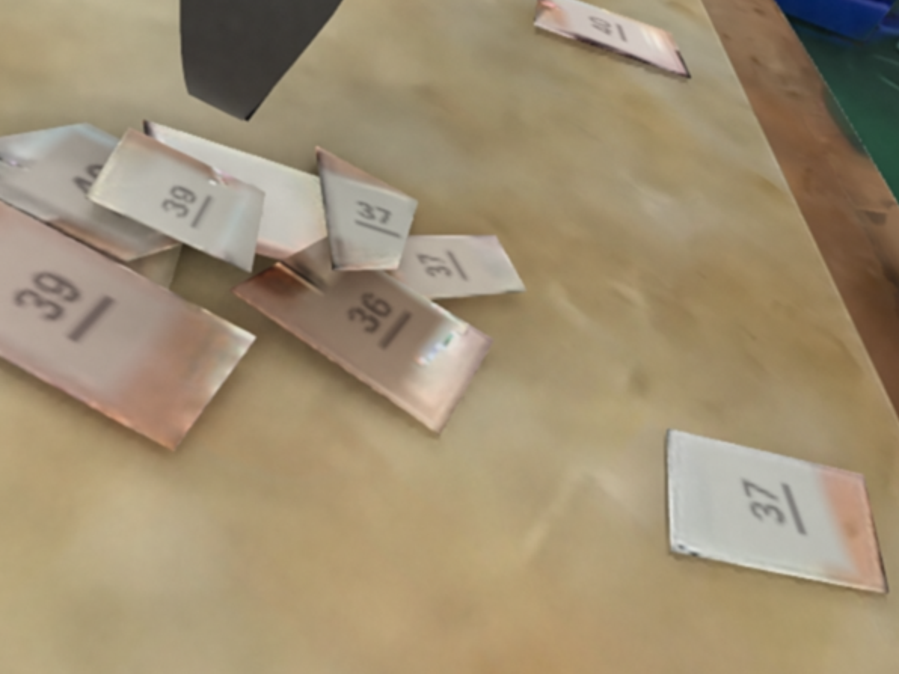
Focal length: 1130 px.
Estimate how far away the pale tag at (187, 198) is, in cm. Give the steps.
True size ≈ 3.3 cm
Opposite edges: (107, 162), (257, 231)
Apparent size = √((257 - 107)² + (231 - 162)²) = 165 px
Distance = focal length × true size / apparent size = 1130 × 3.3 / 165 = 22.6 cm
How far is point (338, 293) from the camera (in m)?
0.237
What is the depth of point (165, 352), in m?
0.207
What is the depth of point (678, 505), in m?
0.234
